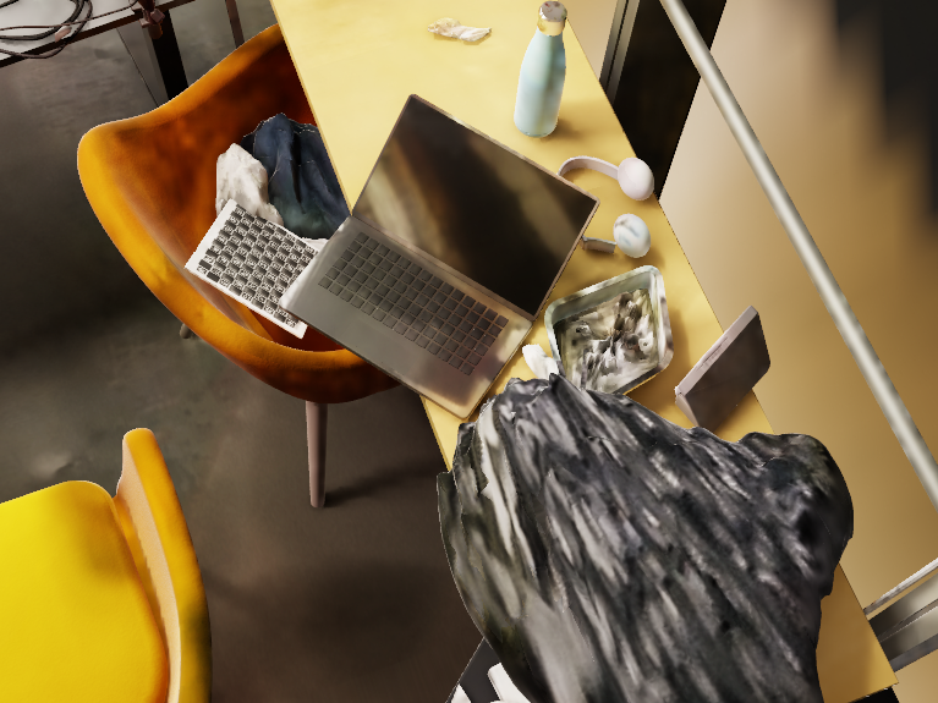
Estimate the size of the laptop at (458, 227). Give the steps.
Physical size ≈ 37.2 cm
Edges: (373, 366), (509, 146)
Size in pixels = √((509 - 373)² + (366 - 146)²) = 259 px
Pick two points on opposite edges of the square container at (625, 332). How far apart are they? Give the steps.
Physical size ≈ 18.3 cm
Edges: (554, 361), (668, 316)
Size in pixels = √((668 - 554)² + (361 - 316)²) = 123 px
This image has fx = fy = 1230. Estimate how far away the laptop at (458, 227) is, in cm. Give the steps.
Distance from the camera = focal length × physical size / size in pixels = 1230 × 37.2 / 259 = 176.7 cm
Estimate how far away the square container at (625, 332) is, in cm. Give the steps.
Distance from the camera = focal length × physical size / size in pixels = 1230 × 18.3 / 123 = 183.0 cm
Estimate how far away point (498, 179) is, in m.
1.78
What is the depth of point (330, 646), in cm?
229.7
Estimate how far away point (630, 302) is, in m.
1.77
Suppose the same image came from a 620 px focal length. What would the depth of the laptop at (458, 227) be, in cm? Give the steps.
Distance from the camera = focal length × physical size / size in pixels = 620 × 37.2 / 259 = 89.1 cm
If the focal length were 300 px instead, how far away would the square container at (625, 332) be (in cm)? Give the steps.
Distance from the camera = focal length × physical size / size in pixels = 300 × 18.3 / 123 = 44.6 cm
